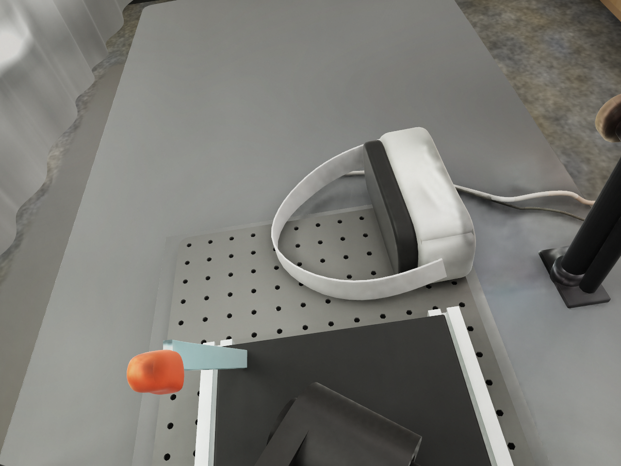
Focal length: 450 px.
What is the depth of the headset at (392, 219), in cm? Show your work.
Actual size ≈ 18.5 cm
Edge pixels: (283, 267), (456, 191)
Apparent size = √((456 − 283)² + (267 − 191)²) = 189 px
Distance from the camera = focal length × actual size / apparent size = 450 × 18.5 / 189 = 44.0 cm
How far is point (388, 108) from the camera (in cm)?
65.7
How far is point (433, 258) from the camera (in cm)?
40.6
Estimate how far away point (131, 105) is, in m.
0.756
